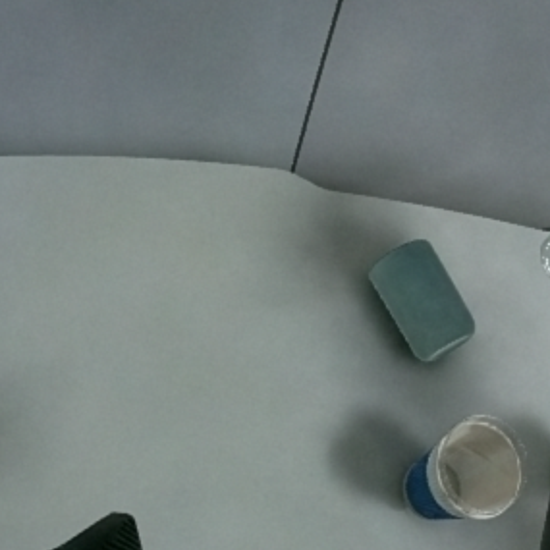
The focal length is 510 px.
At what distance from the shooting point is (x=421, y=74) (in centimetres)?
47.6

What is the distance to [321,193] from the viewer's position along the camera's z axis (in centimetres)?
58.6

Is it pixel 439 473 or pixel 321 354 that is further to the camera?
pixel 321 354

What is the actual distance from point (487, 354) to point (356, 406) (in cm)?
16.5

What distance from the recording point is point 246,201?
0.563 m

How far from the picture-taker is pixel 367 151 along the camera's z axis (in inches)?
22.48

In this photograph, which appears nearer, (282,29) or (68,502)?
(68,502)

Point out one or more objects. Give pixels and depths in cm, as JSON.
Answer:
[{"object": "clear plastic inner cup", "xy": [493, 466], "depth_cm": 36.8}, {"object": "blue sleeved cup", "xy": [427, 479], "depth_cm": 35.0}, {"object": "teal cup", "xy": [421, 313], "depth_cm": 44.5}]

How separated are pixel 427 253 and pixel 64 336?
35.0 centimetres

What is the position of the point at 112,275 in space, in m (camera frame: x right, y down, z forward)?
(-0.160, -0.003, 0.487)

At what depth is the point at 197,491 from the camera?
0.385 m

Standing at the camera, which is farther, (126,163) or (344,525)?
(126,163)

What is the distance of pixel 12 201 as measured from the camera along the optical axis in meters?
0.524

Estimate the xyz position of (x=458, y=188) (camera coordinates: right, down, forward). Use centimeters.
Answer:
(22.9, -11.6, 61.1)

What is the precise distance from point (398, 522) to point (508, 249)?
36.8 cm

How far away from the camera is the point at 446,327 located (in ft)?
1.420

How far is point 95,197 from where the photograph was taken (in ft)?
1.769

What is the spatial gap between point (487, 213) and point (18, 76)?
59.5cm
